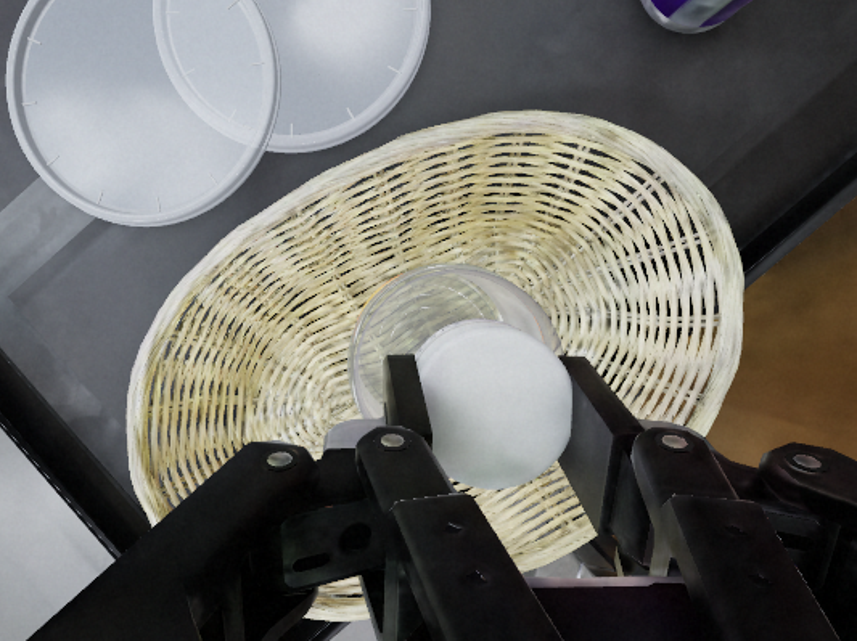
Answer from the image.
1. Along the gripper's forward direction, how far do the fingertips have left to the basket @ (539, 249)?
15.3 cm
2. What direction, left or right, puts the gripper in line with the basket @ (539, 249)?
right
